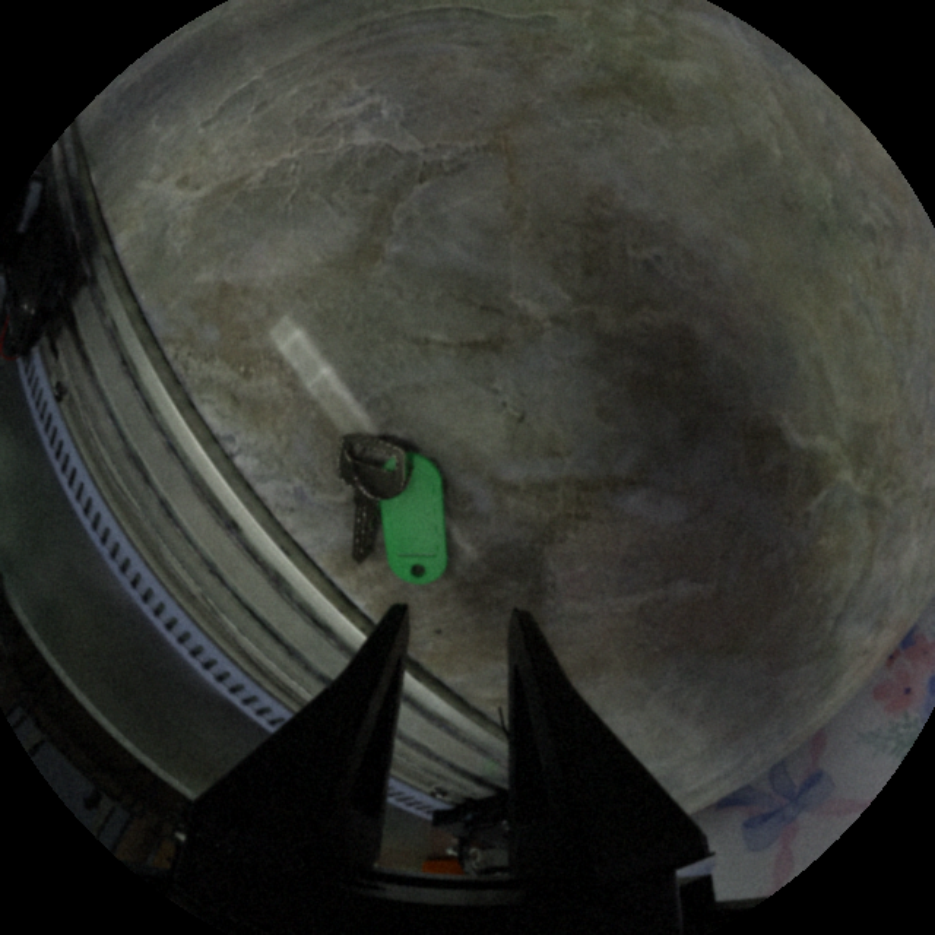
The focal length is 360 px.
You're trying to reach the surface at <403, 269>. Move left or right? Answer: left
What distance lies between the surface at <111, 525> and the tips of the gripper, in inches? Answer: 7.9 in
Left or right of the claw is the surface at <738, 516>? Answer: right
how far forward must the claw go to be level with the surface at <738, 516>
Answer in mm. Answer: 38 mm
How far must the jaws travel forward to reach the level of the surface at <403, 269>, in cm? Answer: 5.7 cm
